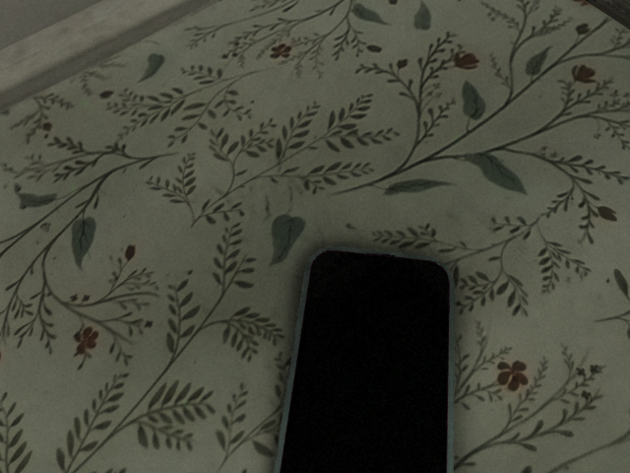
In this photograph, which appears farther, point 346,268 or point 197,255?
point 197,255

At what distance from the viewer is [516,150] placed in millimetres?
251

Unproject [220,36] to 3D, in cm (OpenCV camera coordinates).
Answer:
(-7.0, -14.6, 30.7)

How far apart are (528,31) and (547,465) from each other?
10.60 inches

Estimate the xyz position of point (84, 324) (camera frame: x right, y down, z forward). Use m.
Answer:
(-0.122, 0.047, 0.222)

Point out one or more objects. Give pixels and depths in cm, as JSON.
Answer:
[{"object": "black phone", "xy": [392, 367], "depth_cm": 19.4}]

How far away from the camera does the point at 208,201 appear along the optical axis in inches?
9.81

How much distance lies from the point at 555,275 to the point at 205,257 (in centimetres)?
18.7

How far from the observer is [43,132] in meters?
0.28

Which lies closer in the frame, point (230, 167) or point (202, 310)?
point (202, 310)

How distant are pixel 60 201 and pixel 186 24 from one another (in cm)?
16.2

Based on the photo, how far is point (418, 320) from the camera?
201 mm

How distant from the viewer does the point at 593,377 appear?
197mm

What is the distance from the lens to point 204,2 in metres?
0.34

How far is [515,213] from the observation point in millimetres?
234

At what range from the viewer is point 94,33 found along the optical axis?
33.3cm

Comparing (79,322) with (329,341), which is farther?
(79,322)

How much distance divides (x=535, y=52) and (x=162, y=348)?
0.30 meters
